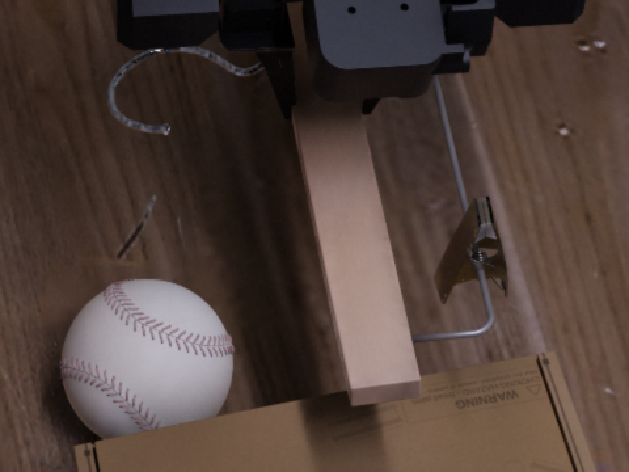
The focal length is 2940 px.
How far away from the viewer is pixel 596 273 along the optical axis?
4.342ft

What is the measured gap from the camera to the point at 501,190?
135.2 cm

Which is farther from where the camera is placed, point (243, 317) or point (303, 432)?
point (243, 317)

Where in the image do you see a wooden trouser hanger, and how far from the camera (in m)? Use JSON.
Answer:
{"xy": [367, 255], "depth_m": 1.162}

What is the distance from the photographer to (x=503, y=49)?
1401 millimetres

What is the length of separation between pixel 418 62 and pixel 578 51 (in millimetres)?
319

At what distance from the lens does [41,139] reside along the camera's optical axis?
1373 millimetres

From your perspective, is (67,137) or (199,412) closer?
(199,412)

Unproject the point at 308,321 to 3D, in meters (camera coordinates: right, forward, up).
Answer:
(-0.003, 1.310, -0.038)

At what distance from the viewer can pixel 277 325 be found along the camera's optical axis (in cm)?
130.9

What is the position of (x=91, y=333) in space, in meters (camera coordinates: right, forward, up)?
(-0.093, 1.228, -0.041)

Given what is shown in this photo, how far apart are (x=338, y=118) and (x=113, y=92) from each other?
0.317ft

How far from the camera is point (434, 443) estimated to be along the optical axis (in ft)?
3.906

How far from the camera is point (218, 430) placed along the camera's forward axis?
3.925 feet

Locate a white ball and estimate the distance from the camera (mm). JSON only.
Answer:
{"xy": [156, 332], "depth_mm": 1220}

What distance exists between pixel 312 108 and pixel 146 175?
0.168m

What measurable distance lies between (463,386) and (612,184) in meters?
0.185

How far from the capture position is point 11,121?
1380 millimetres

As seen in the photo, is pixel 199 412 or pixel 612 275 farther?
pixel 612 275
